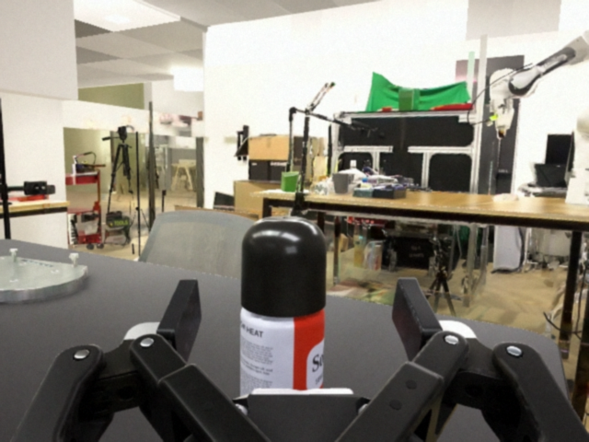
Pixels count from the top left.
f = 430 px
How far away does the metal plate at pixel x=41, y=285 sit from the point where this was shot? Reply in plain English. Depth: 682 mm.
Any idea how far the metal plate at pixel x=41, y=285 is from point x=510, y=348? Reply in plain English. Somewhere around 723 mm.
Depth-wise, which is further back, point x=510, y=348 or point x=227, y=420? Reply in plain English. Point x=510, y=348 is further away.
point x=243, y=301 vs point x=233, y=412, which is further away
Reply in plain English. Farther: point x=243, y=301
